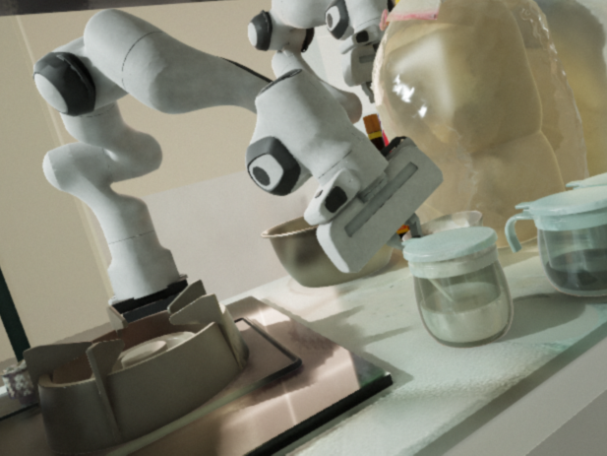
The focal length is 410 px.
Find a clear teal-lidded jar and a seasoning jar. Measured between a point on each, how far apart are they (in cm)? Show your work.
Clear teal-lidded jar: at (572, 257), depth ≈ 39.2 cm
Seasoning jar: at (458, 296), depth ≈ 35.3 cm
Difference in the image plane ≈ 12.3 cm
Depth difference = 39.2 − 35.3 = 3.9 cm
Straight-line distance = √(difference in the image plane² + depth difference²) = √(12.3² + 3.9²) = 12.9 cm
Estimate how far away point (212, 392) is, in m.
0.38
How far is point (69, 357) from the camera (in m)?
0.41
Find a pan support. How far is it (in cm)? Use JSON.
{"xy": [55, 382], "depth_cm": 41.0}
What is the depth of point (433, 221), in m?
0.65
